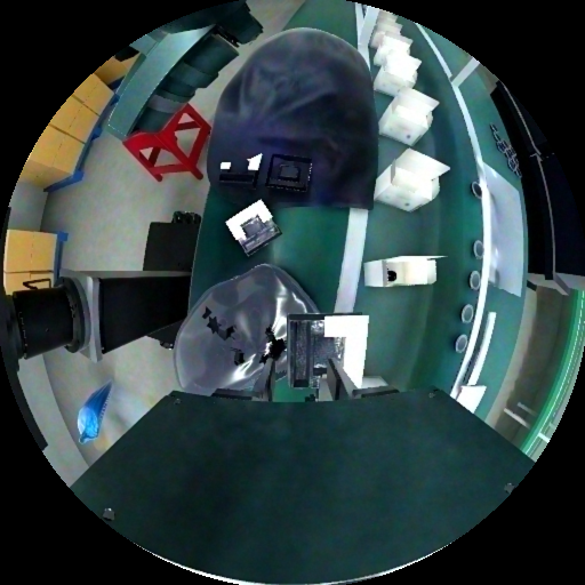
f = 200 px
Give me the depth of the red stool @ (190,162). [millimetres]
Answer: 836 mm
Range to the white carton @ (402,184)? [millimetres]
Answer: 376 mm
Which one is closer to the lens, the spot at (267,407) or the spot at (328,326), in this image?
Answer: the spot at (267,407)
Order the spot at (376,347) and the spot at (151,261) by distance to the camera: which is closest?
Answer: the spot at (376,347)
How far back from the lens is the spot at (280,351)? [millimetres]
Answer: 380 mm
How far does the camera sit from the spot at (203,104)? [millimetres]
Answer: 938 mm
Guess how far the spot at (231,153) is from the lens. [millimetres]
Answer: 363 mm
